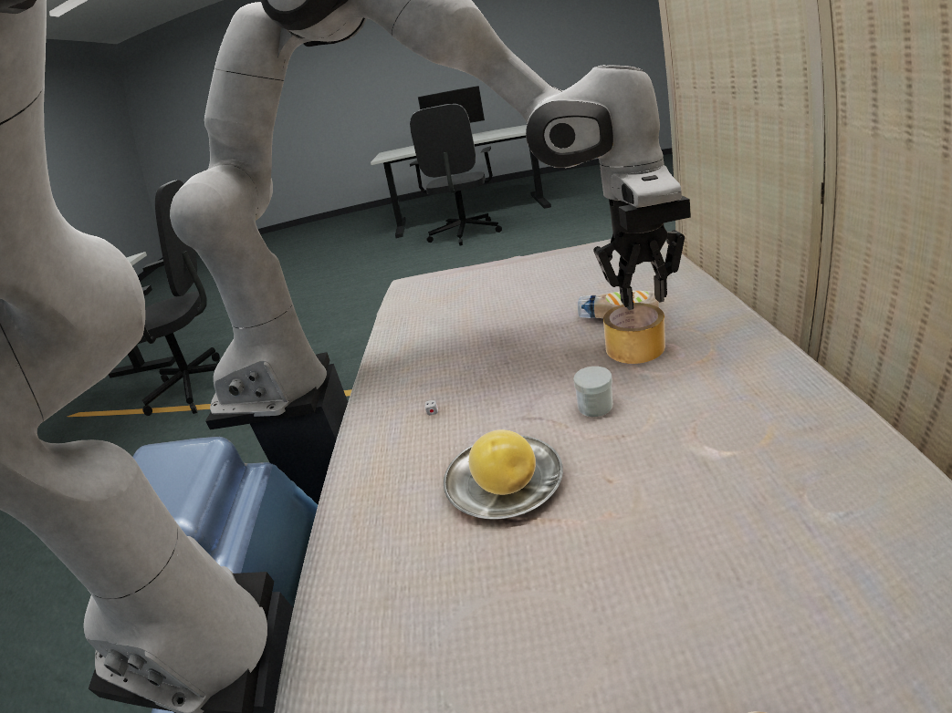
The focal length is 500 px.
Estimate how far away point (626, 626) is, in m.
0.35
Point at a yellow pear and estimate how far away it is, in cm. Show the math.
Pixel: (501, 461)
Edge pixels: (472, 476), (531, 447)
Apparent size = √((531 - 472)² + (476 - 447)²) = 66 px
Actual size ≈ 7.0 cm
Distance = focal length × actual size / apparent size = 500 × 7.0 / 66 = 53.0 cm
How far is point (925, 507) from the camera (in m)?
0.37
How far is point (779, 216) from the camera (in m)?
0.84
